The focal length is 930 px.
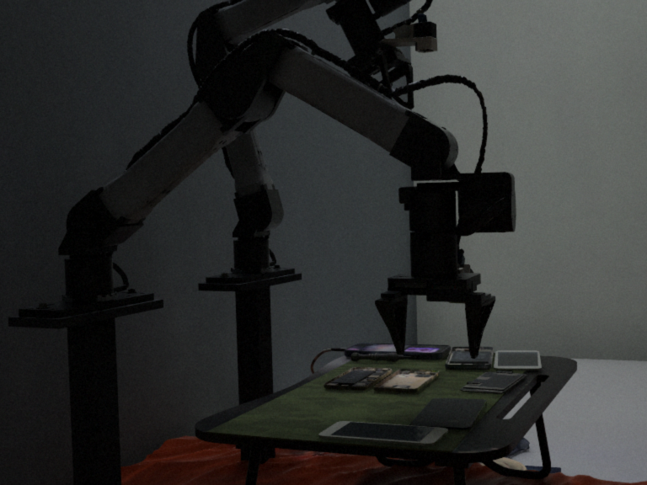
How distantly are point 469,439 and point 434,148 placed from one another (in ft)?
1.10

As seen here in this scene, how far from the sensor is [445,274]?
110.7 centimetres

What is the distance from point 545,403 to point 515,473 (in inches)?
13.84

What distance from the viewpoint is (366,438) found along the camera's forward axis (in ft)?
3.43

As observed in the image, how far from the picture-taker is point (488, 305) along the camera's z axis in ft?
3.66

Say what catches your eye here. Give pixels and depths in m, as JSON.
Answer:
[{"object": "white-framed phone screen", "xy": [393, 436], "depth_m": 1.047}, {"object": "empty gold phone housing", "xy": [409, 377], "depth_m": 1.384}, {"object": "black panel", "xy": [467, 414], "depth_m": 1.138}, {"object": "open dark phone", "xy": [457, 362], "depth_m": 1.459}, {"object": "white phone", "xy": [526, 359], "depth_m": 1.483}]

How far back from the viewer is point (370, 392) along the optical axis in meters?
1.30

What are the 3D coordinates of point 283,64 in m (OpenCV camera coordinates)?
(-0.049, -0.217, 1.136)

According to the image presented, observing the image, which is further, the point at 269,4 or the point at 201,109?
the point at 269,4

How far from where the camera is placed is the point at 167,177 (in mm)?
1204

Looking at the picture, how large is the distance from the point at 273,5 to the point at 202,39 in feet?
0.44

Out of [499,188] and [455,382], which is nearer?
[499,188]

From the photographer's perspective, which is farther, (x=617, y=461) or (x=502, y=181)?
(x=617, y=461)

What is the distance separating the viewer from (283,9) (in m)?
1.58

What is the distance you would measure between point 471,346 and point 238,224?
61.3cm

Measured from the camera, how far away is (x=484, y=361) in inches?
57.14

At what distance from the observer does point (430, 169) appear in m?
1.08

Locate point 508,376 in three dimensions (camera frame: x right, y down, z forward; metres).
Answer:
(0.272, 0.197, 1.355)
